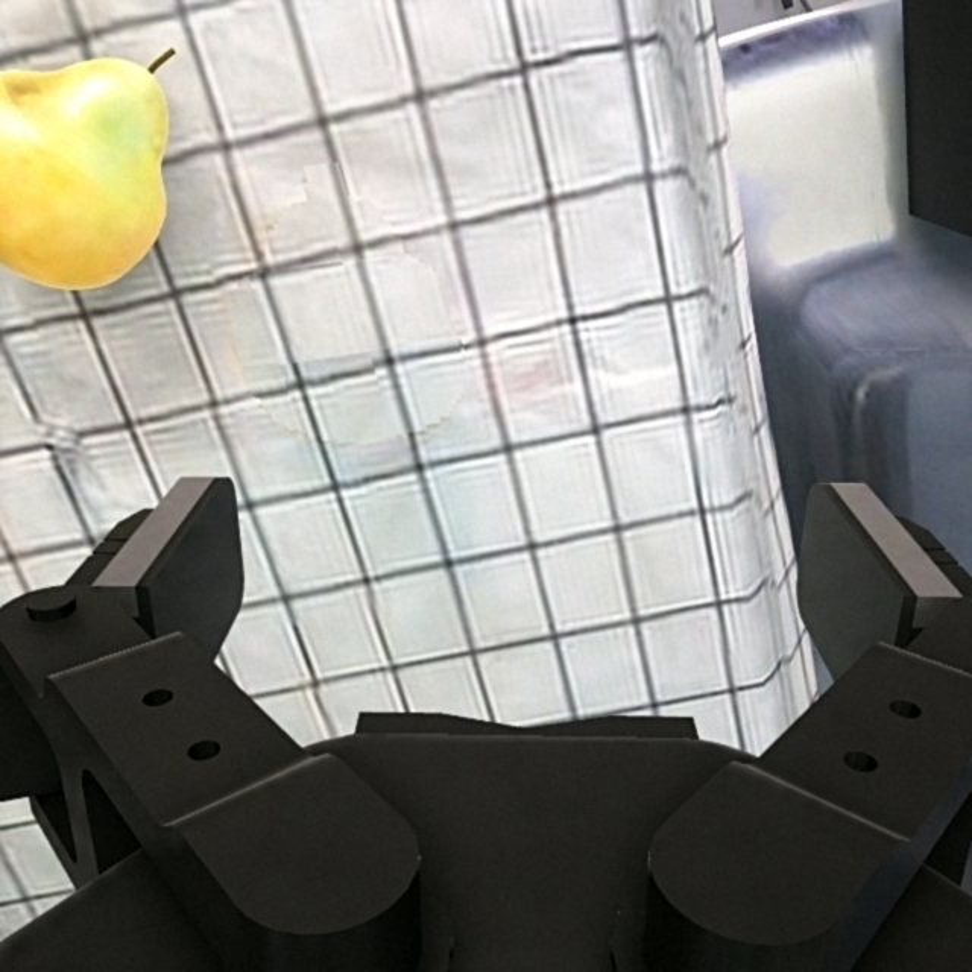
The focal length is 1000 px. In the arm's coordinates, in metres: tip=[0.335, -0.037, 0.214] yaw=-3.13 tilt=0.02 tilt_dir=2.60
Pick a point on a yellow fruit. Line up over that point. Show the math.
Yellow fruit: at (52, 166)
Spot straight below the gripper: (505, 246)
Error right in the image ~ -0.143 m
Error up in the image ~ 0.037 m
Image right, in the arm's axes = (cos(yaw), sin(yaw)) = (cos(-3.13), sin(-3.13)) = (-1.000, -0.012)
Image up, in the arm's axes = (-sin(yaw), cos(yaw)) = (0.012, -1.000)
Move = error right * image right + error up * image up = -0.143 * (-1.000, -0.012) + 0.037 * (0.012, -1.000) = (0.143, -0.035) m
Target = tip + move = (0.335, -0.037) + (0.143, -0.035) = (0.478, -0.072) m
Length of the move = sqrt(0.143**2 + (-0.035)**2) = 0.147 m
Lined up already (within 0.02 m)? 0.147 >= 0.02, so no
